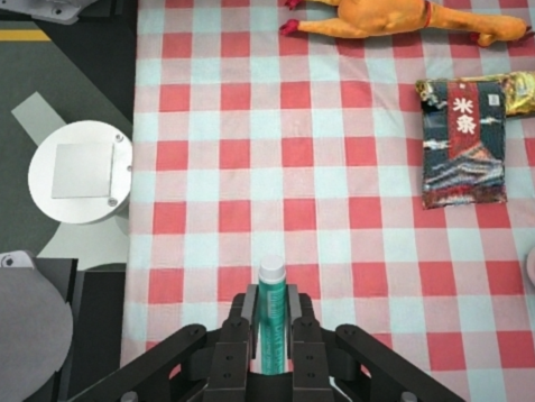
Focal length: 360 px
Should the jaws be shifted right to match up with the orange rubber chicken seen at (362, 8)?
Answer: yes
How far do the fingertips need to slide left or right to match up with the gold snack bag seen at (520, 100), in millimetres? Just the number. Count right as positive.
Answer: +316
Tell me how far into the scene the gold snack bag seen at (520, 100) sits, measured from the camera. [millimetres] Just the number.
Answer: 457
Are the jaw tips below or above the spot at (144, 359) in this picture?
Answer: above
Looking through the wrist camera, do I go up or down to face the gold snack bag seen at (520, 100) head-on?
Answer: up
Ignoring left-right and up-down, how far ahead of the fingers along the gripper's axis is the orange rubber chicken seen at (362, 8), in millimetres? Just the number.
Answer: 304
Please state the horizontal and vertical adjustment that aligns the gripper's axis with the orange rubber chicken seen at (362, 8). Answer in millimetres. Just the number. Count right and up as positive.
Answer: (+111, +241)
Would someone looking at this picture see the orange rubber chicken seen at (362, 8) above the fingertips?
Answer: yes
